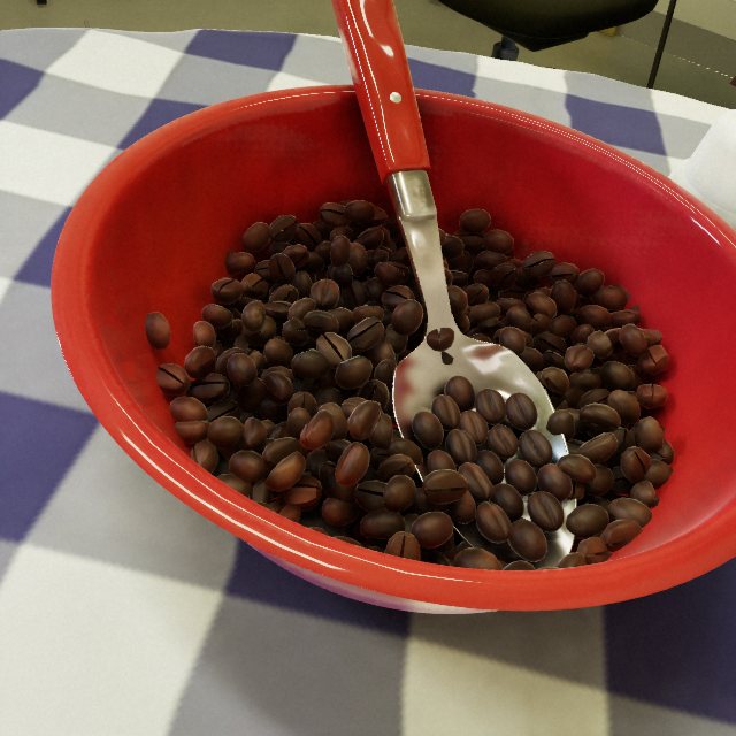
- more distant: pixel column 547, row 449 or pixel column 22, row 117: Pixel column 22, row 117.
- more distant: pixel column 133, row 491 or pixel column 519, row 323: Pixel column 519, row 323.
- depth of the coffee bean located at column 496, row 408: 18.7 centimeters.
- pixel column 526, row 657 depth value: 16.7 centimeters.
